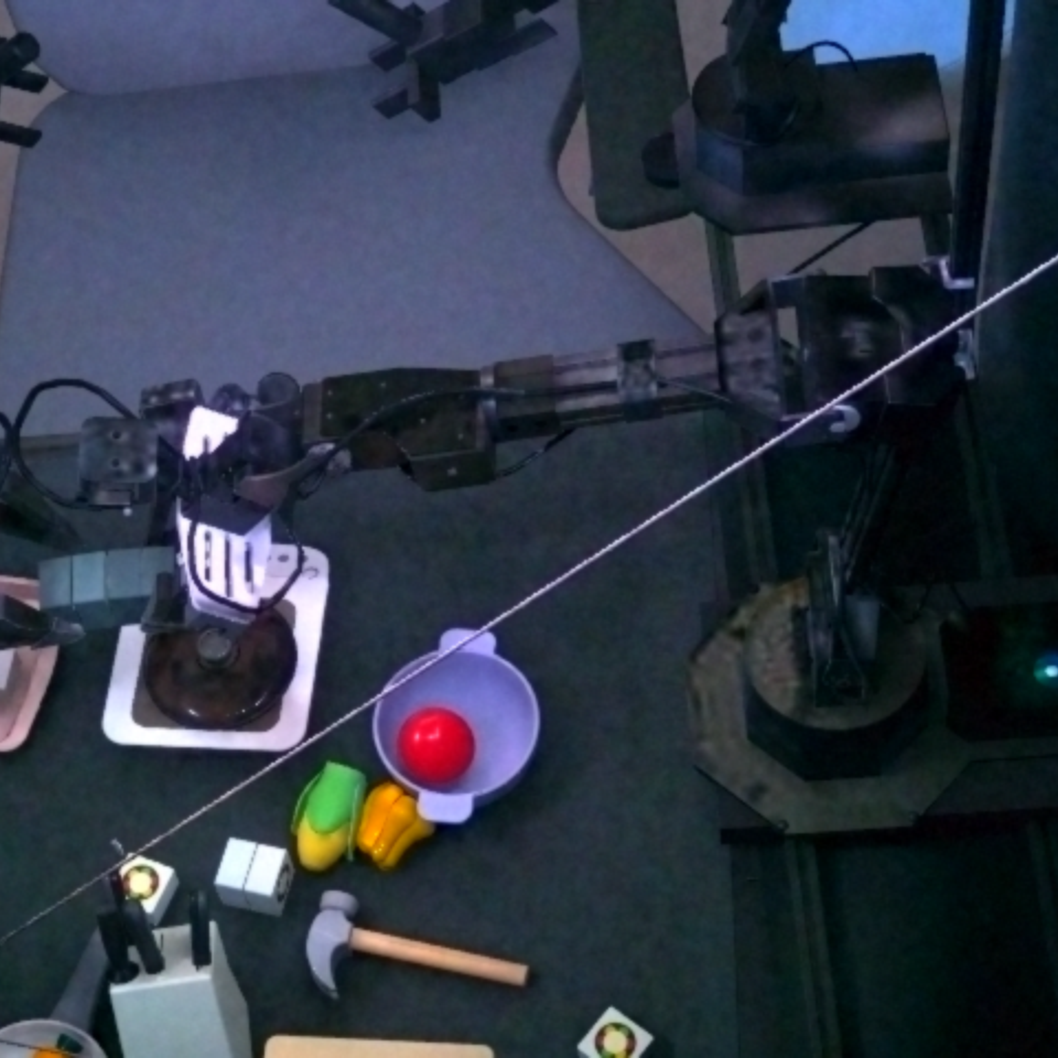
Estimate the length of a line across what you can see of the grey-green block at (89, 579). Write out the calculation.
Physical span ≈ 5.0 cm
Edge pixels: (86, 553), (96, 628)
Span in pixels = √((96 − 86)² + (628 − 553)²) = 76 px
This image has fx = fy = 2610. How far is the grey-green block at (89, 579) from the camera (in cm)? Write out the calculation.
Depth = focal length × physical span / span in pixels = 2610 × 5.0 / 76 = 171.7 cm
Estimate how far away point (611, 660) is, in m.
1.94
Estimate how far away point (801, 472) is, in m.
2.01
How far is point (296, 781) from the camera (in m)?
1.93
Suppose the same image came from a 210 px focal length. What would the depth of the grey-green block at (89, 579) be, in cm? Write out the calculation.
Depth = focal length × physical span / span in pixels = 210 × 5.0 / 76 = 13.8 cm
